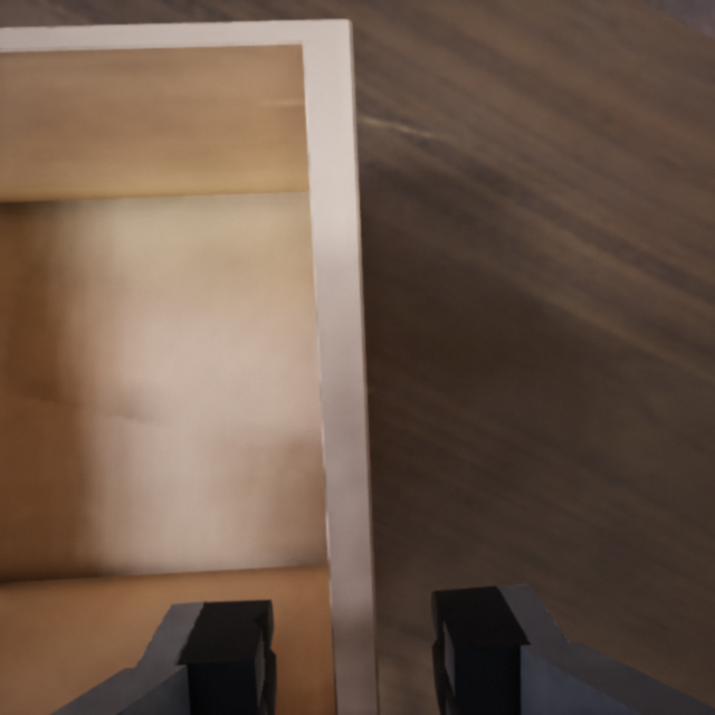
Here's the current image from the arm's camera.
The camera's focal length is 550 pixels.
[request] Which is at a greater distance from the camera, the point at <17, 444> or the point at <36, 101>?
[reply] The point at <17, 444>.
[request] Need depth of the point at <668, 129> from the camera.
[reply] 150mm.
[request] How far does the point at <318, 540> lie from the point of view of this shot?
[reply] 157mm.
